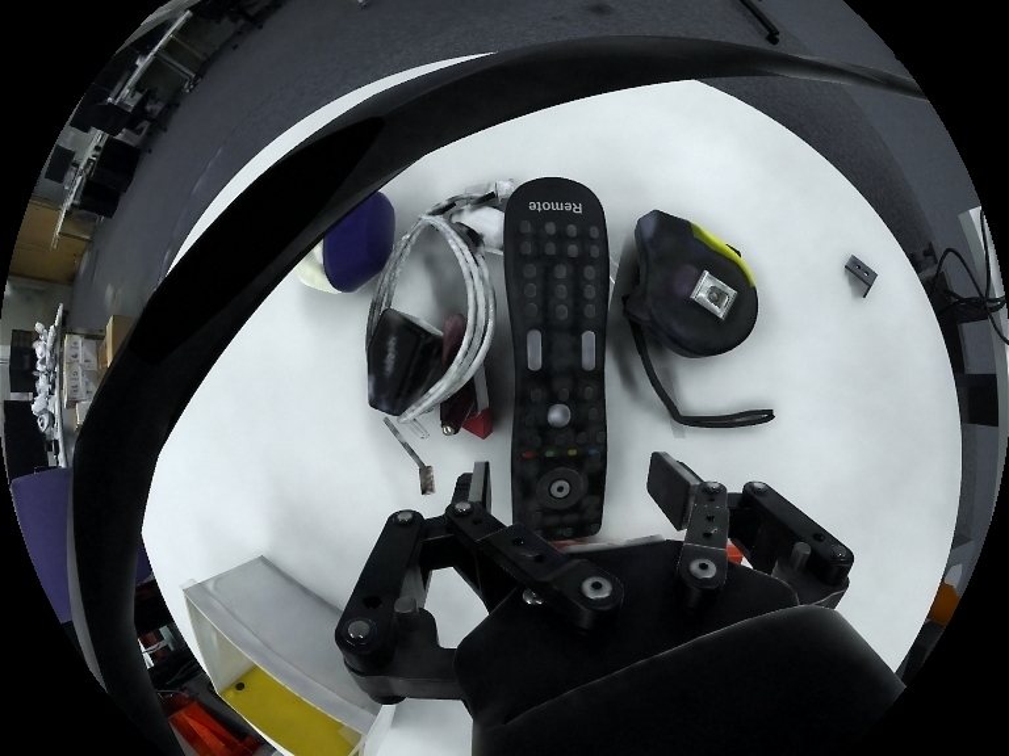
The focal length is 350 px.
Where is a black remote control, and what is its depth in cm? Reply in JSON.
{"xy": [538, 230], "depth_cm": 15.1}
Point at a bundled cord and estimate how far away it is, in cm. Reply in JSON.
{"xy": [405, 368], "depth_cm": 17.3}
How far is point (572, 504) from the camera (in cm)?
17.6
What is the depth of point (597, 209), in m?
0.149
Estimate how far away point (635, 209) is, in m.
0.198
